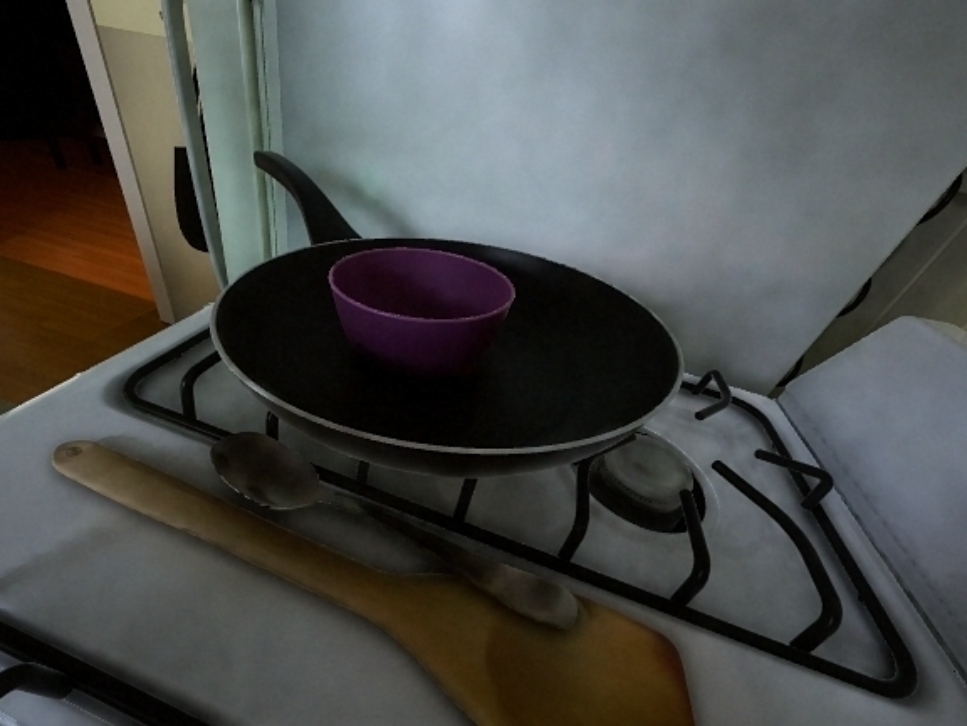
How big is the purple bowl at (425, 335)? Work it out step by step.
Physical size ≈ 10.0 cm
Edges: (337, 311), (508, 311)
Size in pixels = 508 - 337 = 171 px
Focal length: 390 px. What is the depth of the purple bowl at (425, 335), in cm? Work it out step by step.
Depth = focal length × physical size / size in pixels = 390 × 10.0 / 171 = 22.8 cm
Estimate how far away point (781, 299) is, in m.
0.40
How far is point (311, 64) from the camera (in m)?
0.41
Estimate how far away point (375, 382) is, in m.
0.24
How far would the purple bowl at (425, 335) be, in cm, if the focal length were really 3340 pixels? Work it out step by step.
Depth = focal length × physical size / size in pixels = 3340 × 10.0 / 171 = 195.3 cm
